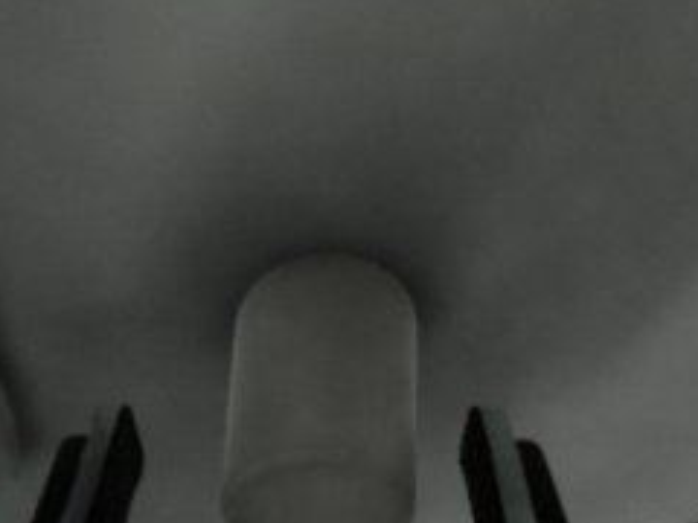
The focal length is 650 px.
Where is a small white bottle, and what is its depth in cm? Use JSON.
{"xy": [309, 387], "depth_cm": 11.8}
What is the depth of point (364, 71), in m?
0.12
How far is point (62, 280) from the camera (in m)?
0.15
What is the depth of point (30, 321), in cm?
16.1
